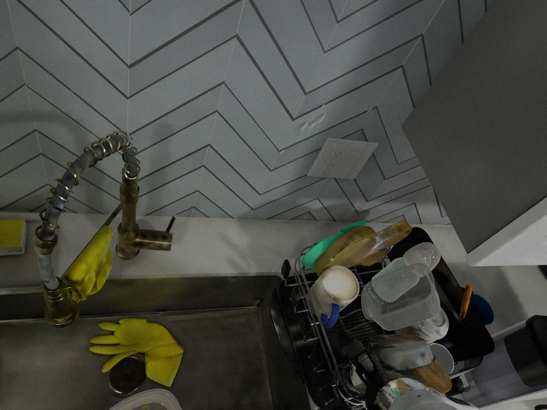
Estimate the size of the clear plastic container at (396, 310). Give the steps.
Physical size ≈ 15.4 cm
Edge pixels: (362, 311), (435, 286)
Apparent size = √((435 - 362)² + (311 - 286)²) = 77 px
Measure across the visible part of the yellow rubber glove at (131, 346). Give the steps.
Physical size ≈ 21.6 cm
Edge pixels: (92, 338), (181, 358)
Apparent size = √((181 - 92)² + (358 - 338)²) = 91 px
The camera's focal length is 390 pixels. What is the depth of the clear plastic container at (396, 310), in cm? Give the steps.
Distance from the camera = focal length × physical size / apparent size = 390 × 15.4 / 77 = 78.0 cm
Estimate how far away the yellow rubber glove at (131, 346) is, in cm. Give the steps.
Distance from the camera = focal length × physical size / apparent size = 390 × 21.6 / 91 = 92.6 cm
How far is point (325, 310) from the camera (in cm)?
79.7
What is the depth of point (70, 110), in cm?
64.4
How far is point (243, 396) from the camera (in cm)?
96.2
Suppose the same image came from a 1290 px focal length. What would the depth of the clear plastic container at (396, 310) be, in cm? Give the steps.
Distance from the camera = focal length × physical size / apparent size = 1290 × 15.4 / 77 = 258.0 cm
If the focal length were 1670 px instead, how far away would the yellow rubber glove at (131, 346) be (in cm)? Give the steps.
Distance from the camera = focal length × physical size / apparent size = 1670 × 21.6 / 91 = 396.4 cm
